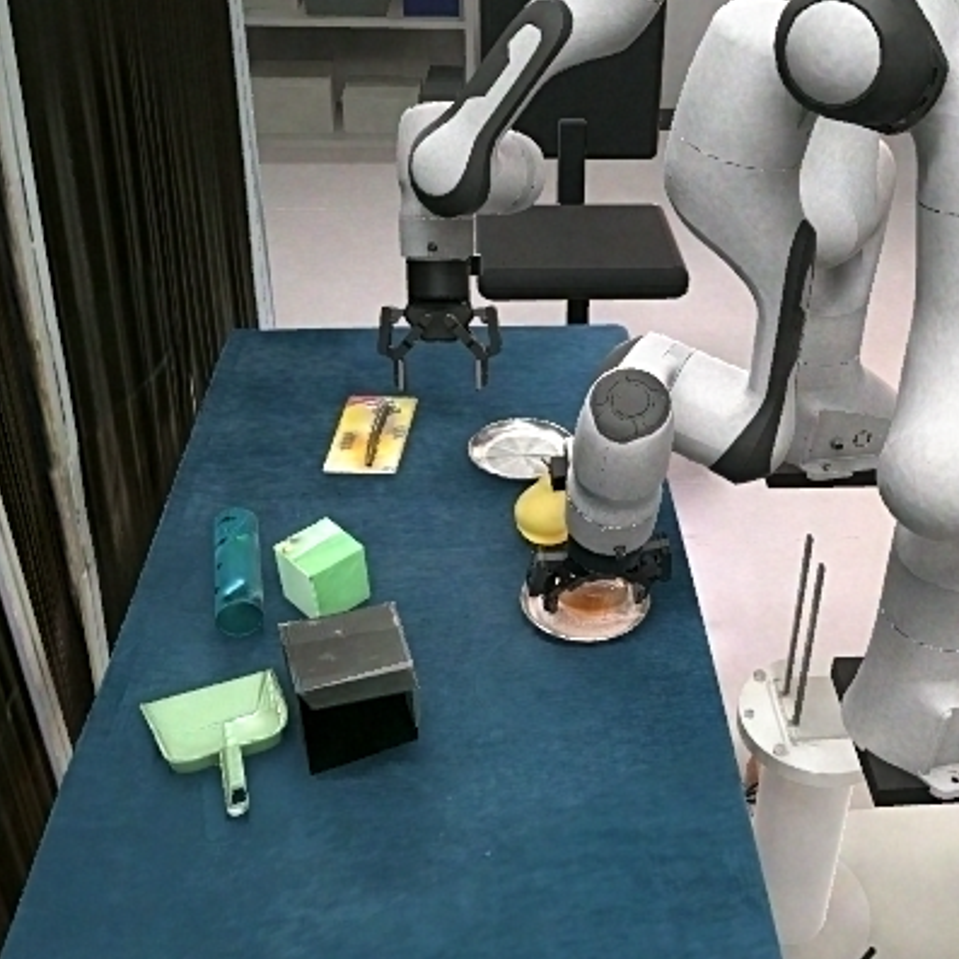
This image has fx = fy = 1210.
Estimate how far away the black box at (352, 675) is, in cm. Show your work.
Real size ≈ 13.3 cm
Endpoints: (340, 613), (368, 756)
Apparent size = sqrt((368 - 340)^2 + (756 - 613)^2) = 146 px
Distance = focal length * real size / apparent size = 1210 * 13.3 / 146 = 110.2 cm
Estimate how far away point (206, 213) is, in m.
1.88
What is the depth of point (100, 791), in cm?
106.4
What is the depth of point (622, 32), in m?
1.28
